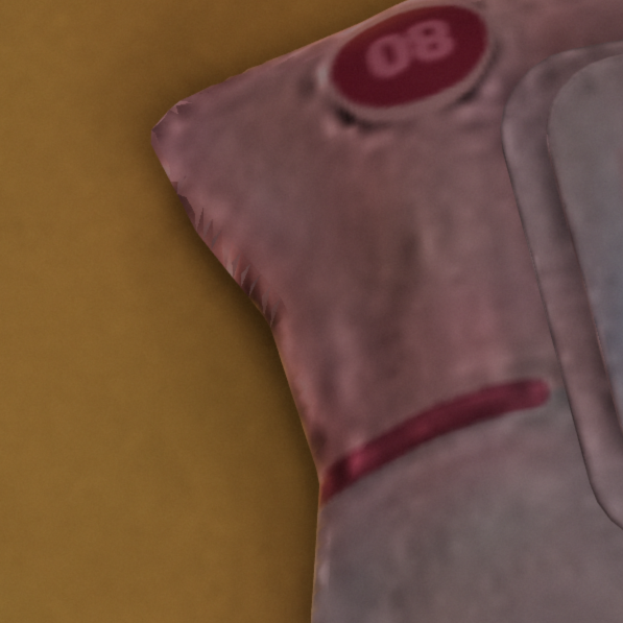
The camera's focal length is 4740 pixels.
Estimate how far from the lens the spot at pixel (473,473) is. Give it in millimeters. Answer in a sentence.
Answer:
The camera is separated from the spot at pixel (473,473) by 531 mm.
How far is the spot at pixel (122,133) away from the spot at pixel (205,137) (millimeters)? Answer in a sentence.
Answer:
Between the spot at pixel (122,133) and the spot at pixel (205,137), the distance is 19 mm.
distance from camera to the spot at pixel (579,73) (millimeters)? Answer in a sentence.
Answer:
Measured from the camera, the spot at pixel (579,73) is 539 mm away.
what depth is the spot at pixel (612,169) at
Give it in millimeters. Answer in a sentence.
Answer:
The distance between the camera and the spot at pixel (612,169) comes out to 535 mm.
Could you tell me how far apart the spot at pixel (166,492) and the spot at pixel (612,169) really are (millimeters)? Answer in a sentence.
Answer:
A straight line from the spot at pixel (166,492) to the spot at pixel (612,169) would be 70 mm long.
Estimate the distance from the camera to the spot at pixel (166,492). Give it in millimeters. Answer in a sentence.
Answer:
Measured from the camera, the spot at pixel (166,492) is 565 mm away.
